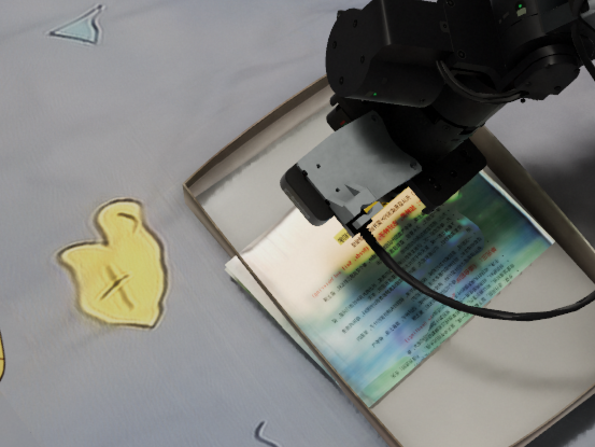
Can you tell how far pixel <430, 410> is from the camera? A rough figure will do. About 2.0 m.
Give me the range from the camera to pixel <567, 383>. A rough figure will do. About 2.0 m.
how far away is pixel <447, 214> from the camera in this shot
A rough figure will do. About 2.1 m.
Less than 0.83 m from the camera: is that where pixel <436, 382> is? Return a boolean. False
